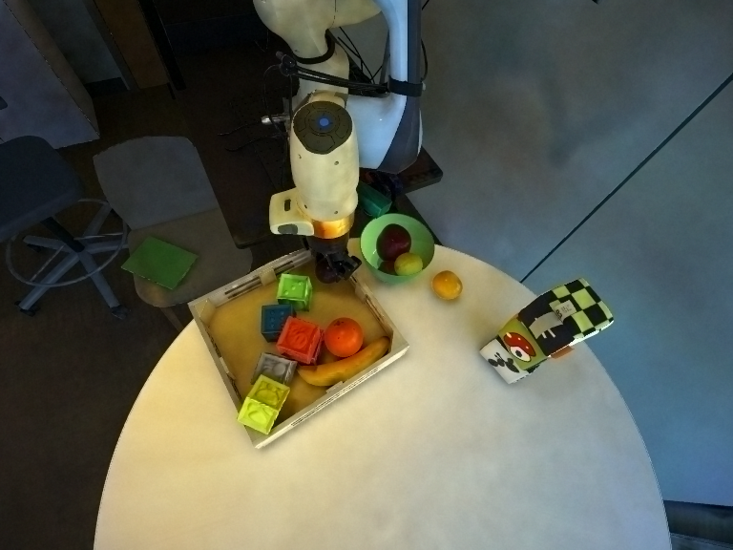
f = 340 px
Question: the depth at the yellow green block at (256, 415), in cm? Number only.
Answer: 51.8

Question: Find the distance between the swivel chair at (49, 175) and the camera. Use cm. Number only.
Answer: 134.2

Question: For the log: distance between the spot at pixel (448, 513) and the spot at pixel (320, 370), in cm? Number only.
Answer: 30.5

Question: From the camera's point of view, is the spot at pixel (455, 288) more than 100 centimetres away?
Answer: no

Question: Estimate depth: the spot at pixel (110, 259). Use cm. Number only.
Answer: 160.1

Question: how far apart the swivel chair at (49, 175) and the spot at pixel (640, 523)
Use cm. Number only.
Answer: 201.9

